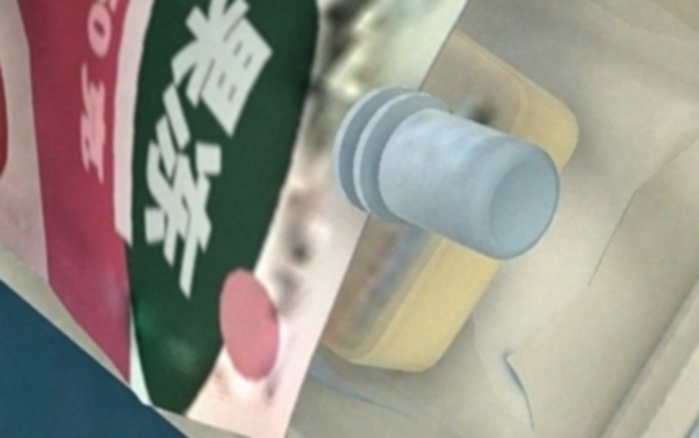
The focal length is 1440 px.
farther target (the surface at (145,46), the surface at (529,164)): surface at (145,46)
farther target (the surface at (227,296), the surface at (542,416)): surface at (542,416)
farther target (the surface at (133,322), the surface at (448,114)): surface at (133,322)
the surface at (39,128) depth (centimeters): 26.2
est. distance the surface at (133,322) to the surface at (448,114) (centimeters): 7.2
